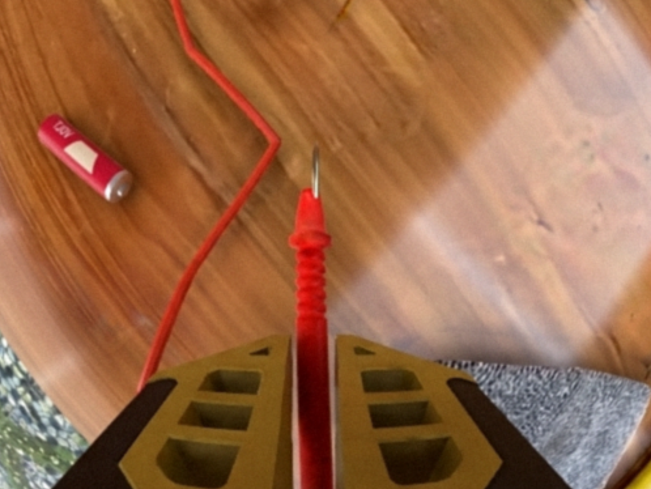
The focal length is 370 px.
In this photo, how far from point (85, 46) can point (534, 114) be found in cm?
19.7

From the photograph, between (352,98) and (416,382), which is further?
(352,98)

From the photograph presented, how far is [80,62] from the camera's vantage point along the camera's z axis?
126mm

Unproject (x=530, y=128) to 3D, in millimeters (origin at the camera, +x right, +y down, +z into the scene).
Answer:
(83, -46, 130)

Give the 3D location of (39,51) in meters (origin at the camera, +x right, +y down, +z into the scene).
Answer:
(-0.139, -0.089, 0.125)

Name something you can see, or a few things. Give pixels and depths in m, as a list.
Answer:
- red battery (100, 179): 0.122 m

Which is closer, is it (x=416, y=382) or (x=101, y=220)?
(x=416, y=382)

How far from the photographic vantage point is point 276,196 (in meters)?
0.136

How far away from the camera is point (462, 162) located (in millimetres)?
134

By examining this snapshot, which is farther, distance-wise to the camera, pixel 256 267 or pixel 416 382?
pixel 256 267

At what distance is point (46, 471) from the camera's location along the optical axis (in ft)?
3.294

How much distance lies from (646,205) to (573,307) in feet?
0.213

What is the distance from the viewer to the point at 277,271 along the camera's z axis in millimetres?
141

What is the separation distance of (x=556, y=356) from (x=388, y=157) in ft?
0.403

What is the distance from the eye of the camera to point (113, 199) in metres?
0.127

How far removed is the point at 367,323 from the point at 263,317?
0.041 metres

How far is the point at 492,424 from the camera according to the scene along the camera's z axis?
4.8 centimetres

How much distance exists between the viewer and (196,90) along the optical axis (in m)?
0.130
